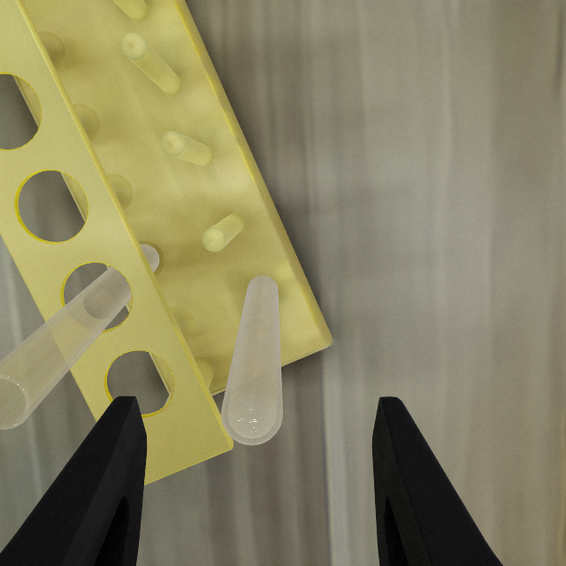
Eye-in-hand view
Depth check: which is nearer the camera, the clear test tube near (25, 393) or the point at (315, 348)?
The clear test tube near (25, 393)
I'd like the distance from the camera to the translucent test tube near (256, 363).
Around 15.3 centimeters
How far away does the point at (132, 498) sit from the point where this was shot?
Around 9.9 centimeters
